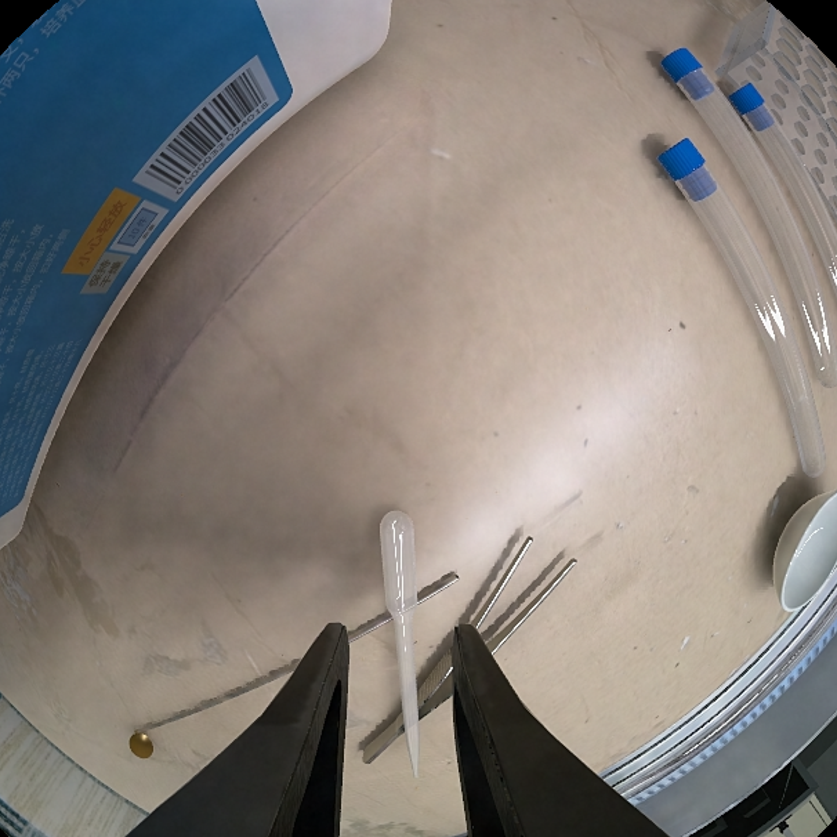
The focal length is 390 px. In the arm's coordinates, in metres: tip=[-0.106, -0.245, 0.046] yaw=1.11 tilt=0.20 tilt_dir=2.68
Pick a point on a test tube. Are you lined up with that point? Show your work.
Test tube: pixel (825, 368)
Where the gripper would land: (402, 592)
Error right in the image ≈ 0.188 m
Error up in the image ≈ 0.081 m
Image right, in the arm's axes = (cos(yaw), sin(yaw)) = (cos(1.11), sin(1.11)) = (0.445, 0.896)
Image up, in the arm's axes = (-sin(yaw), cos(yaw)) = (-0.896, 0.445)
Move = error right · image right + error up · image up = 0.188 · (0.445, 0.896) + 0.081 · (-0.896, 0.445) = (0.011, 0.204) m
Goal = tip + move = (-0.106, -0.245) + (0.011, 0.204) = (-0.095, -0.041) m
Distance to move = √(0.011² + 0.204²) = 0.204 m
Lined up (within 0.02 m)? 0.204 ≥ 0.02, so no
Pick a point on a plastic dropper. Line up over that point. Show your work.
Plastic dropper: pixel (395, 521)
Where the gripper would land: (402, 592)
Error right in the image ≈ -0.001 m
Error up in the image ≈ 0.023 m
Image right, in the arm's axes = (cos(yaw), sin(yaw)) = (cos(1.11), sin(1.11)) = (0.445, 0.896)
Image up, in the arm's axes = (-sin(yaw), cos(yaw)) = (-0.896, 0.445)
Move = error right · image right + error up · image up = -0.001 · (0.445, 0.896) + 0.023 · (-0.896, 0.445) = (-0.021, 0.009) m
Goal = tip + move = (-0.106, -0.245) + (-0.021, 0.009) = (-0.127, -0.236) m
Distance to move = √((-0.021)² + 0.009²) = 0.023 m
Already lined up (within 0.02 m)? 0.023 ≥ 0.02, so no
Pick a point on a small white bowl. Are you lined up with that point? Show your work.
Small white bowl: pixel (814, 529)
Where the gripper would land: (402, 592)
Error right in the image ≈ 0.220 m
Error up in the image ≈ -0.003 m
Image right, in the arm's axes = (cos(yaw), sin(yaw)) = (cos(1.11), sin(1.11)) = (0.445, 0.896)
Image up, in the arm's axes = (-sin(yaw), cos(yaw)) = (-0.896, 0.445)
Move = error right · image right + error up · image up = 0.220 · (0.445, 0.896) + (-0.003) · (-0.896, 0.445) = (0.101, 0.196) m
Goal = tip + move = (-0.106, -0.245) + (0.101, 0.196) = (-0.005, -0.049) m
Distance to move = √(0.101² + 0.196²) = 0.220 m
Lined up (within 0.02 m)? 0.220 ≥ 0.02, so no
